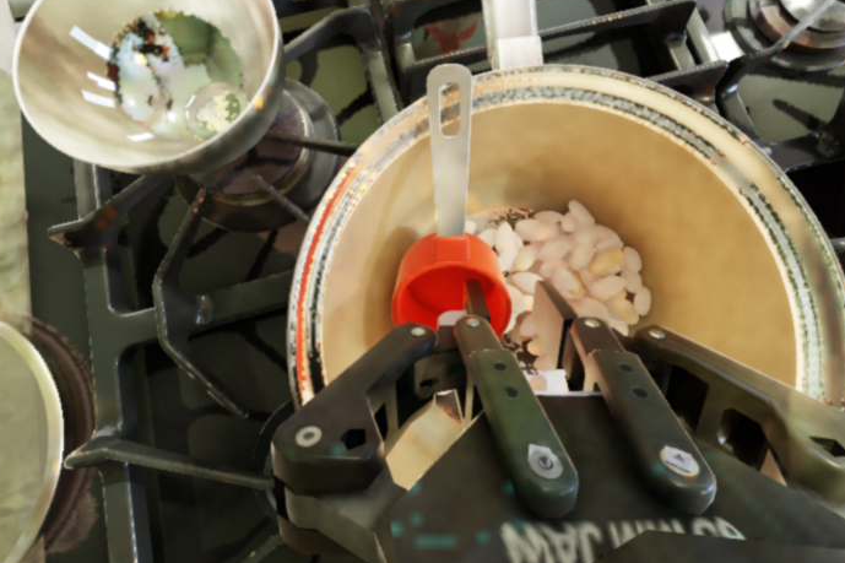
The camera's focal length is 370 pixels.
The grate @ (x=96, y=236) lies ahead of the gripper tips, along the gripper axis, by 67 mm.
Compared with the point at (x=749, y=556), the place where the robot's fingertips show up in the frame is higher.
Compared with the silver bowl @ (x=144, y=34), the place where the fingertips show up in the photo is lower.
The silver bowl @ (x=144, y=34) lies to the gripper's left.
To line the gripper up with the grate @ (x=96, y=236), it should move 243 mm left and 10 mm up.
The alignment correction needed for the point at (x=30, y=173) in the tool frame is 338 mm left and 41 mm up.
